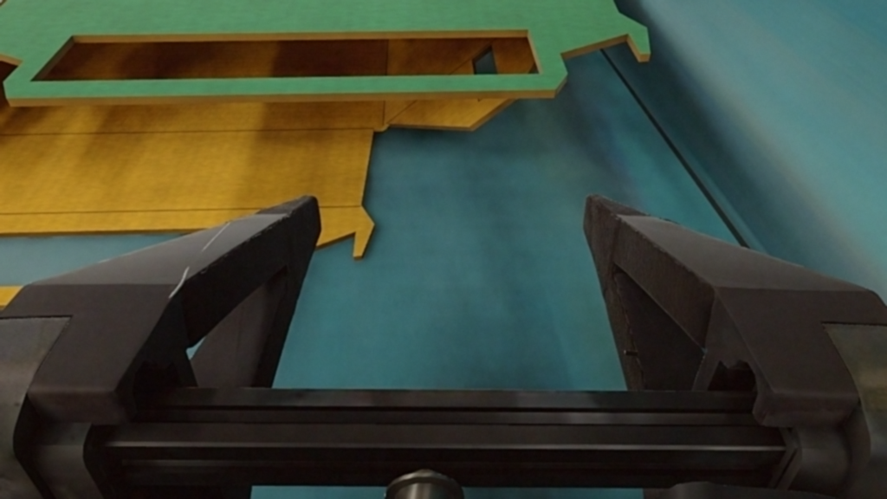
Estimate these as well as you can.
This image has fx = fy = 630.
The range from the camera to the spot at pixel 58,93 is 17 cm.
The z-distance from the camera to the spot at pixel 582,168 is 29 cm.
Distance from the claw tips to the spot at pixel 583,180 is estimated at 13 cm.
